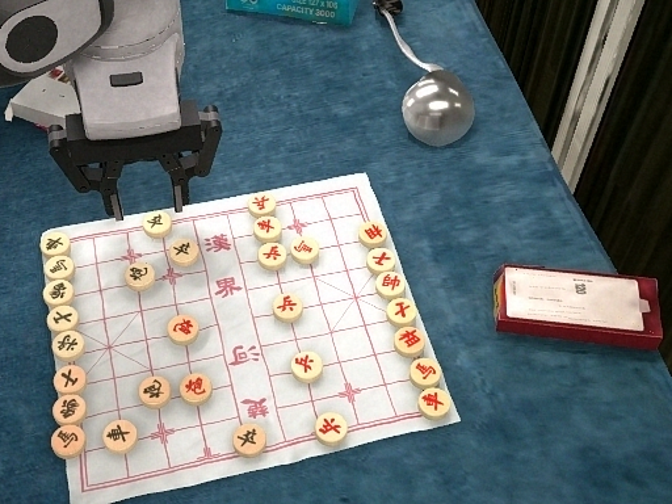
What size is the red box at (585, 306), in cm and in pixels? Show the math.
Physical span ≈ 13.7 cm
Endpoints: (493, 296), (659, 315)
Span in pixels = sqrt((659 - 493)^2 + (315 - 296)^2) = 167 px
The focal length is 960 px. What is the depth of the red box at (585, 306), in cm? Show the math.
Depth = focal length * physical span / span in pixels = 960 * 13.7 / 167 = 78.8 cm
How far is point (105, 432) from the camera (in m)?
0.718
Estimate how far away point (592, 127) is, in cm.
94.7
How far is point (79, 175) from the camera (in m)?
0.762
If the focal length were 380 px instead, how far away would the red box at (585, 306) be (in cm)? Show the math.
Depth = focal length * physical span / span in pixels = 380 * 13.7 / 167 = 31.2 cm
